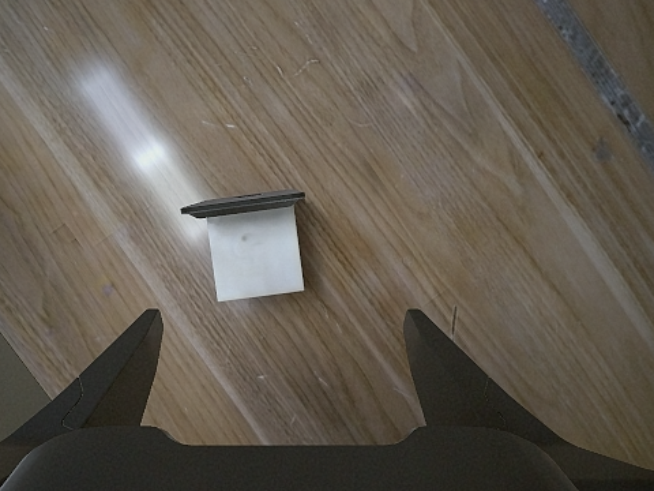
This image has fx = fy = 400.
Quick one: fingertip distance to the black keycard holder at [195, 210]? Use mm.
Around 83 mm

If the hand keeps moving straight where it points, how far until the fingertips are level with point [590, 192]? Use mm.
Around 167 mm

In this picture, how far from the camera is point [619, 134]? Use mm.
Around 302 mm

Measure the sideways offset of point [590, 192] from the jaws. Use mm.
Right: 231 mm

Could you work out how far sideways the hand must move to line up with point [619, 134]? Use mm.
Right: 251 mm

